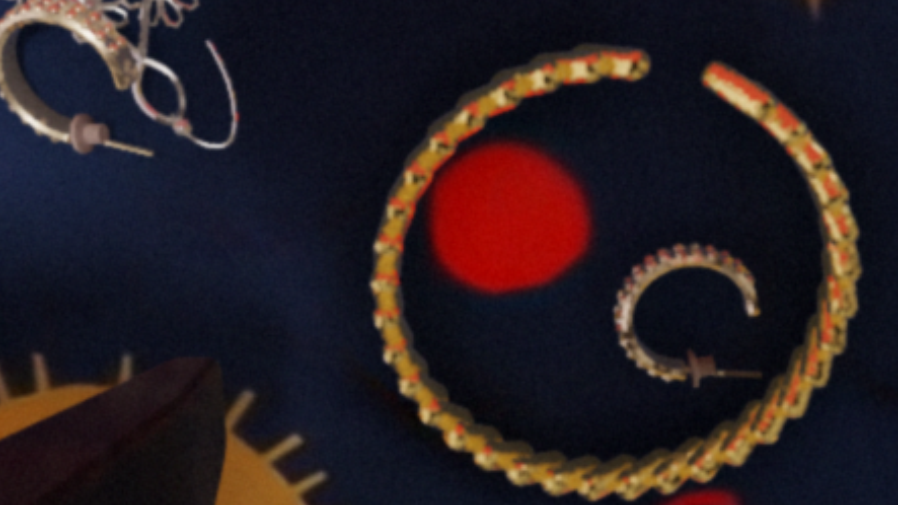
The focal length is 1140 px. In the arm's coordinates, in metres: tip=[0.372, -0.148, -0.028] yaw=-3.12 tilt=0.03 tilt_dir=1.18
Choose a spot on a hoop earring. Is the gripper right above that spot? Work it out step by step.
Hoop earring: at (104, 41)
Spot straight below the gripper: (556, 276)
Offset right in the image ≈ -0.051 m
Offset up in the image ≈ 0.031 m
Image right, in the arm's axes = (cos(yaw), sin(yaw)) = (cos(-3.12), sin(-3.12)) = (-1.000, -0.022)
Image up, in the arm's axes = (-sin(yaw), cos(yaw)) = (0.022, -1.000)
Move = offset right × image right + offset up × image up = -0.051 × (-1.000, -0.022) + 0.031 × (0.022, -1.000) = (0.052, -0.030) m
New position = tip + move = (0.372, -0.148) + (0.052, -0.030) = (0.424, -0.178) m
Length of the move = √(0.052² + (-0.030)²) = 0.060 m
Lined up (within 0.02 m)? 0.060 ≥ 0.02, so no
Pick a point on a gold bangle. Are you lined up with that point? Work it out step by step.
Gold bangle: at (795, 390)
Spot straight below the gripper: (556, 276)
Offset right in the image ≈ 0.030 m
Offset up in the image ≈ -0.012 m
Image right, in the arm's axes = (cos(yaw), sin(yaw)) = (cos(-3.12), sin(-3.12)) = (-1.000, -0.022)
Image up, in the arm's axes = (-sin(yaw), cos(yaw)) = (0.022, -1.000)
Move = offset right × image right + offset up × image up = 0.030 × (-1.000, -0.022) + (-0.012) × (0.022, -1.000) = (-0.030, 0.011) m
New position = tip + move = (0.372, -0.148) + (-0.030, 0.011) = (0.342, -0.137) m
Length of the move = √((-0.030)² + 0.011²) = 0.032 m
Lined up (within 0.02 m)? 0.032 ≥ 0.02, so no
